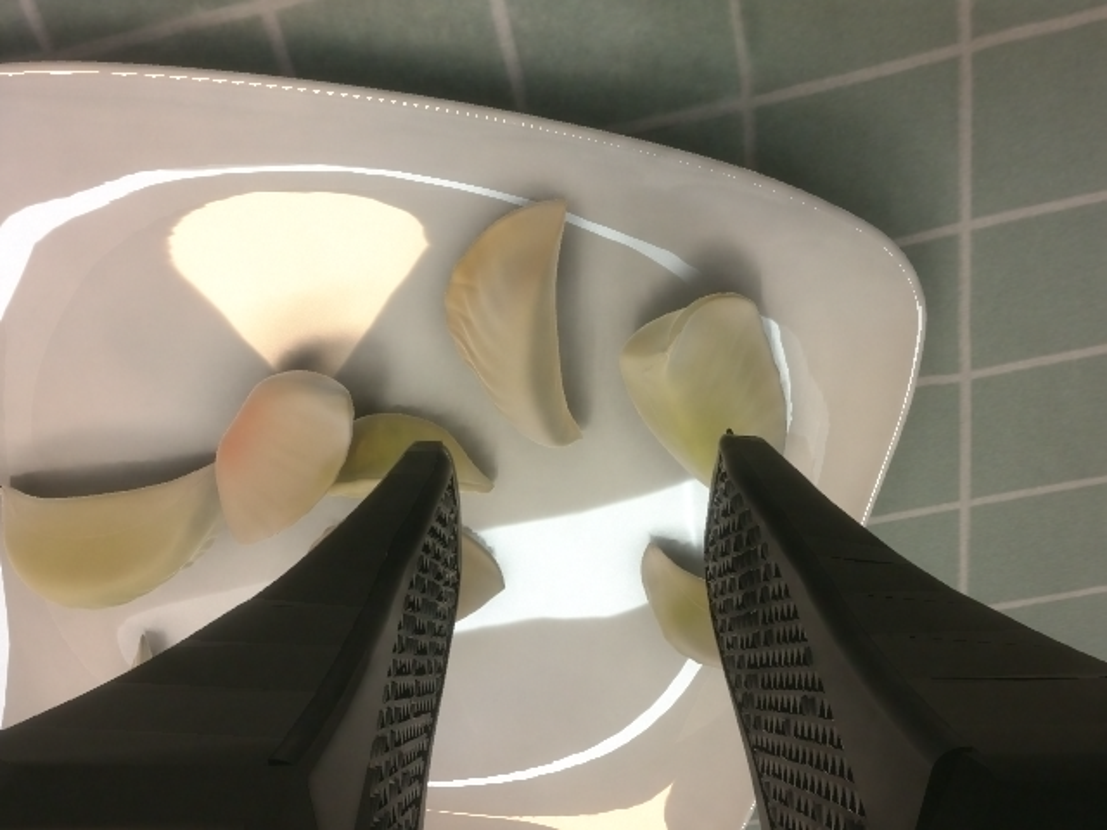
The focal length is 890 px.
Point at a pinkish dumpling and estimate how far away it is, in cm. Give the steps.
Location: (313, 431)
Edge pixels: (230, 425), (328, 488)
Size in the image = √((328 − 230)² + (488 − 425)²) = 117 px
Real size ≈ 2.7 cm
Distance = focal length × real size ÷ size in the image = 890 × 2.7 ÷ 117 = 20.5 cm
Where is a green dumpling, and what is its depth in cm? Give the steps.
Location: (730, 370)
Edge pixels: (643, 419), (774, 362)
Size in the image = √((774 − 643)² + (419 − 362)²) = 143 px
Real size ≈ 3.3 cm
Distance = focal length × real size ÷ size in the image = 890 × 3.3 ÷ 143 = 20.5 cm
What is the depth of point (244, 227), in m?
0.201
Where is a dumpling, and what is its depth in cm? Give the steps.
Location: (516, 376)
Edge pixels: (502, 218), (518, 430)
Size in the image = √((518 − 502)² + (430 − 218)²) = 213 px
Real size ≈ 4.7 cm
Distance = focal length × real size ÷ size in the image = 890 × 4.7 ÷ 213 = 19.6 cm
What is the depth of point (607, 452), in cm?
22.8
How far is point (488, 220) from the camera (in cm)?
20.0
